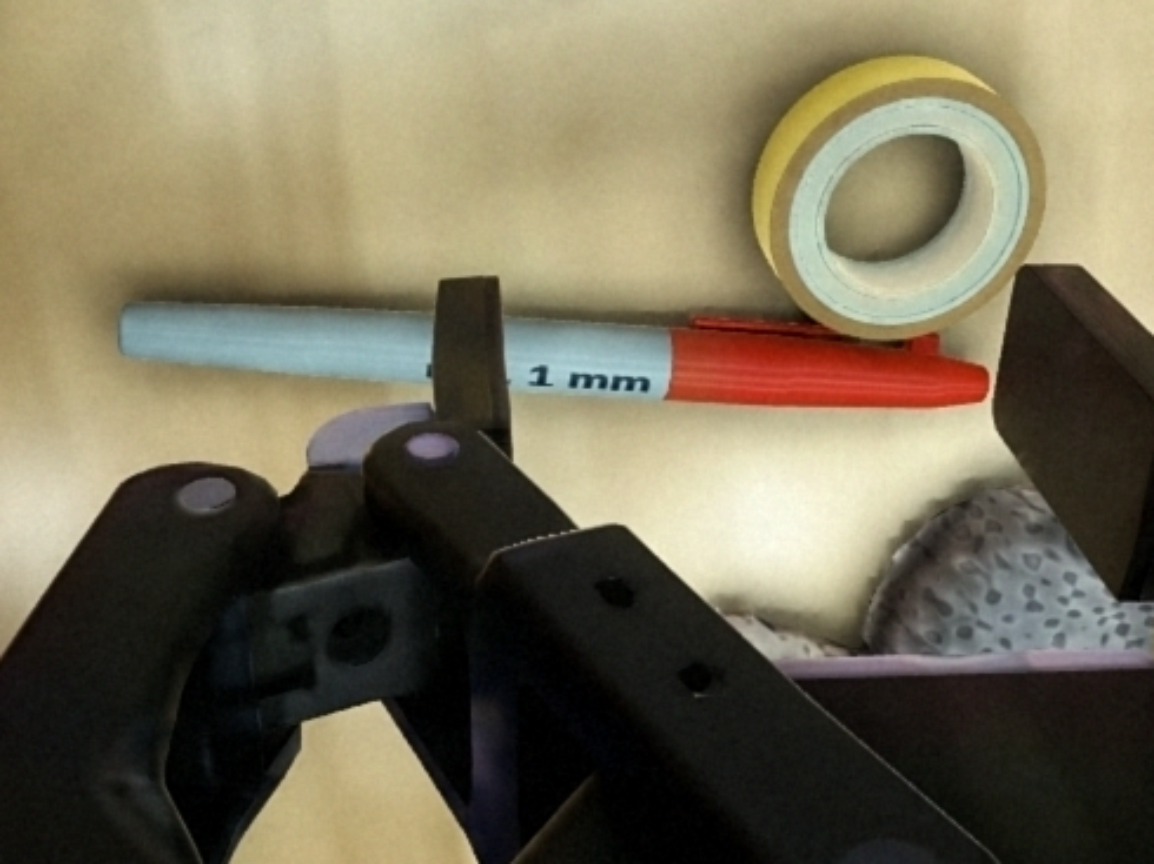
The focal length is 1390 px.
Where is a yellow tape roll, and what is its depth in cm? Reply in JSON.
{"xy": [987, 264], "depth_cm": 21.7}
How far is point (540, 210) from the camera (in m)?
0.221
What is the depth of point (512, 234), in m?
0.222
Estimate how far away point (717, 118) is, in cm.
21.5
